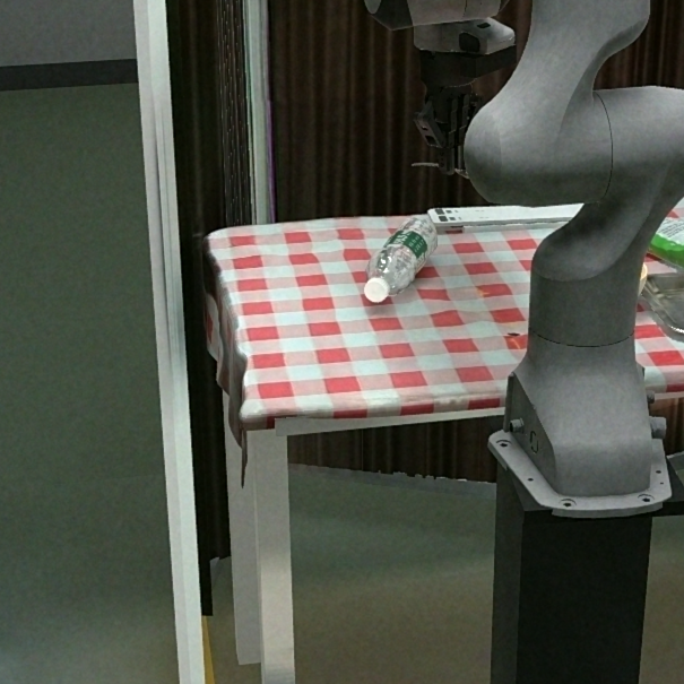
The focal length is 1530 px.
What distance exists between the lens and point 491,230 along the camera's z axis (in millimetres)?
2248

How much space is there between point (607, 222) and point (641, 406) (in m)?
0.19

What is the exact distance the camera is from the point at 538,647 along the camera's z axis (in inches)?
66.20

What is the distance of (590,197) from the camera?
149.2 centimetres

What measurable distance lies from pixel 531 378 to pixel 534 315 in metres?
0.07

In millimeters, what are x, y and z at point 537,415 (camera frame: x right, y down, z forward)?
(199, 75, 1562)

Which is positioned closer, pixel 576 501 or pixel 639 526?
pixel 576 501

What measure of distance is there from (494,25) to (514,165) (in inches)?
22.45

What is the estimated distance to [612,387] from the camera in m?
1.55

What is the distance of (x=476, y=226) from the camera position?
224.3cm

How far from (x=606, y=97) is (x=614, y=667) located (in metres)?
0.64

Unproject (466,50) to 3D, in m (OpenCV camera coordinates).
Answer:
(0.158, -0.371, 1.950)

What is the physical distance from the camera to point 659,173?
1.48 metres

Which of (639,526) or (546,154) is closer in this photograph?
(546,154)

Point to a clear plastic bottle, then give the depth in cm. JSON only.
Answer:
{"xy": [412, 240], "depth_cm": 206.8}

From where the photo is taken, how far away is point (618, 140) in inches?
57.53

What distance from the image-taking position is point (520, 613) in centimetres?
166.0
